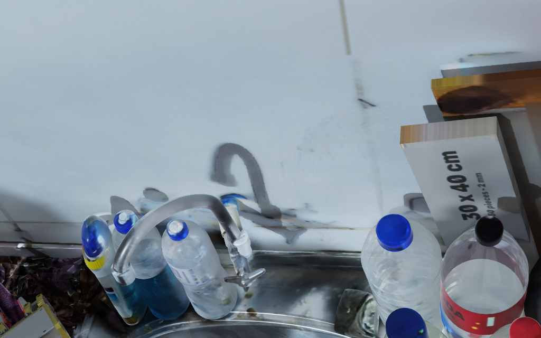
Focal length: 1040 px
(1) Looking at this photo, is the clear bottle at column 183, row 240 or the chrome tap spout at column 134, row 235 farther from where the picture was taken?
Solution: The clear bottle.
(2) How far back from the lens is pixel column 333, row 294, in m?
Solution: 1.48 metres.
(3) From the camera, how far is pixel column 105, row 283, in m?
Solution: 1.39 metres.
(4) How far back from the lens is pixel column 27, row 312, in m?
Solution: 1.36 metres.
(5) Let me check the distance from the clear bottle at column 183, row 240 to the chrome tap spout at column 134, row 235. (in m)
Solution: 0.24 metres.
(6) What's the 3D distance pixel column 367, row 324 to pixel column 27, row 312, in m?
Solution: 0.46 metres.
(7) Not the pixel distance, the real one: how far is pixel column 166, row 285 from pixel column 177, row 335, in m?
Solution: 0.13 metres.
